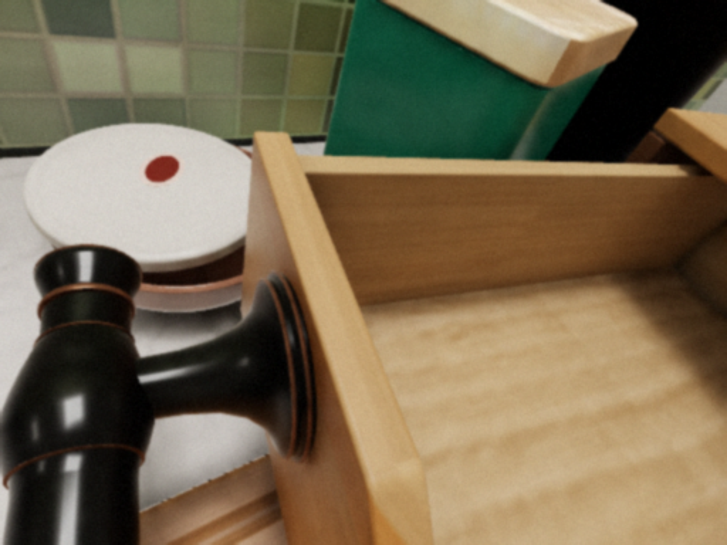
the point at [554, 112] observed depth ... 20.6 centimetres
straight-line distance the point at [554, 112] to the point at [169, 505] ... 23.2 centimetres
distance from camera to the point at [101, 10] ... 22.3 centimetres
the point at [169, 505] z distance from camera ... 14.4 centimetres
